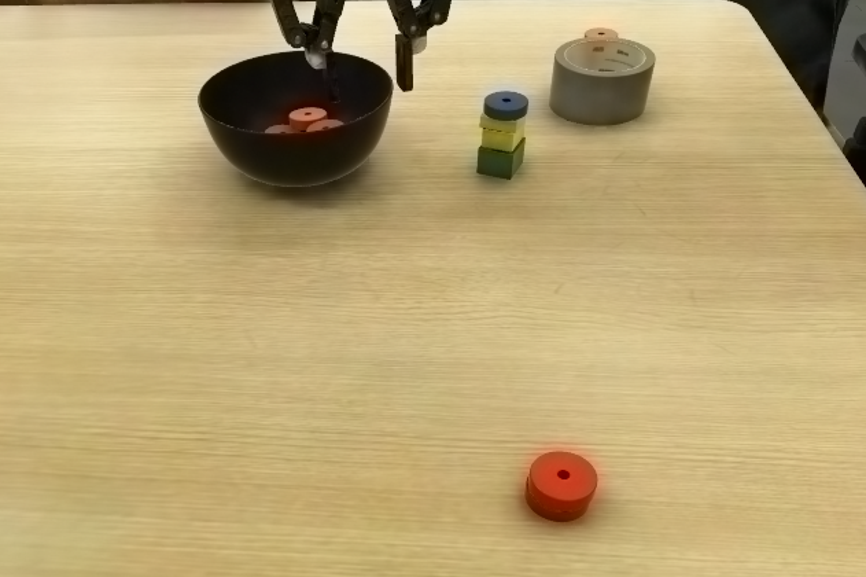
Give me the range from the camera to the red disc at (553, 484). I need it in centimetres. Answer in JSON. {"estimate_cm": 45.0}
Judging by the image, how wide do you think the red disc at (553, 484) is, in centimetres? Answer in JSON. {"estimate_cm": 3.7}
